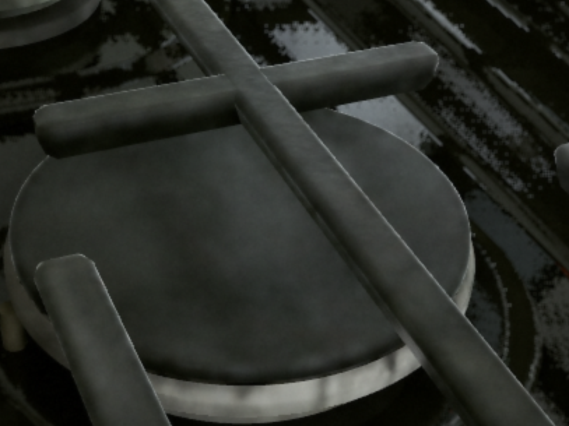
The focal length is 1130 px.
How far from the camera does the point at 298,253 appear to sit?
0.242m

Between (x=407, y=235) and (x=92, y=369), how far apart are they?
0.103 meters

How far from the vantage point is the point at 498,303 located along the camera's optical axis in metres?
0.269

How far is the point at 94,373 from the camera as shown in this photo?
0.164m

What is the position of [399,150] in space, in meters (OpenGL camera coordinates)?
(0.028, 0.016, -0.279)

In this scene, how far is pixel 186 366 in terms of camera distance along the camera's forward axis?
0.216 m

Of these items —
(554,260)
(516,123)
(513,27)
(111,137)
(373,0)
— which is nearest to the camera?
(111,137)

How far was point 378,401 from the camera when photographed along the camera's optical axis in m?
0.241

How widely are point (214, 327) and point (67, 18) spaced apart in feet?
0.595

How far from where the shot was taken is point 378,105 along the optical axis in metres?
0.352

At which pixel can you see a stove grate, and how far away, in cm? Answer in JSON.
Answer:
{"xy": [463, 375], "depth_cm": 16.6}

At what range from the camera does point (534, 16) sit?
35.3cm

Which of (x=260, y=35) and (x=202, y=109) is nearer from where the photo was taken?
(x=202, y=109)

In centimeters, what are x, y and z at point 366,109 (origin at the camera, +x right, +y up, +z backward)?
(2.6, 3.2, -34.9)

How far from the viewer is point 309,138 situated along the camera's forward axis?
0.217 metres

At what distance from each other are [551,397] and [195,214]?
9.0 centimetres

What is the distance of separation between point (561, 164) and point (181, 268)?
80mm

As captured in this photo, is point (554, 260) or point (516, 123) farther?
point (516, 123)
